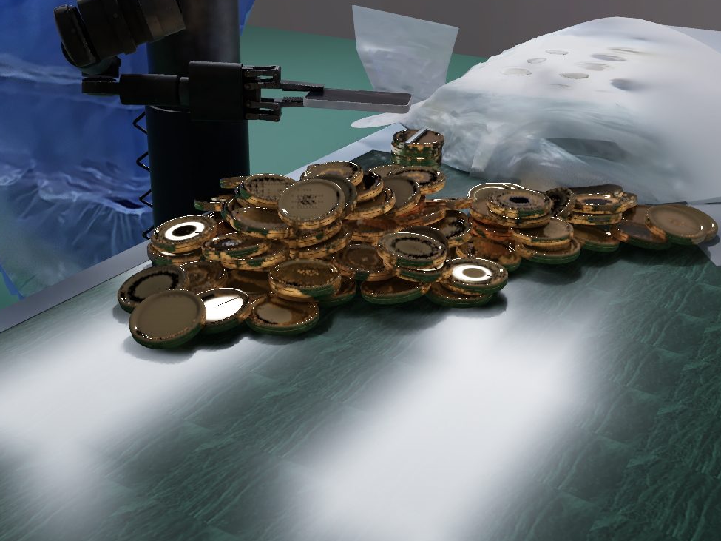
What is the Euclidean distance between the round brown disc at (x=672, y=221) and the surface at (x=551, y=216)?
I get 0.15 meters.

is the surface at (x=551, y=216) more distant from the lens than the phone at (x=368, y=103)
no

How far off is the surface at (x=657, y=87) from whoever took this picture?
Estimated at 1.51 meters.

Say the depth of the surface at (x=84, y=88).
The camera is 1.47 meters from the surface at (x=84, y=88).

